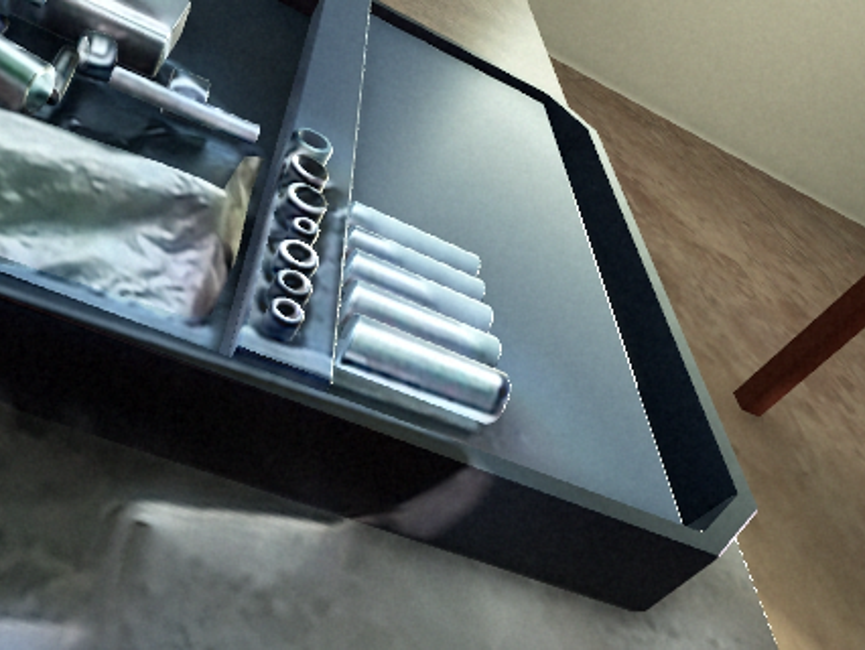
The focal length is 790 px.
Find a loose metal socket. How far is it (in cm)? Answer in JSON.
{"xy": [98, 51], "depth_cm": 38.8}
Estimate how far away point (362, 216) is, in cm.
34.1
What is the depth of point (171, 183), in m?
0.318
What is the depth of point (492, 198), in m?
0.462
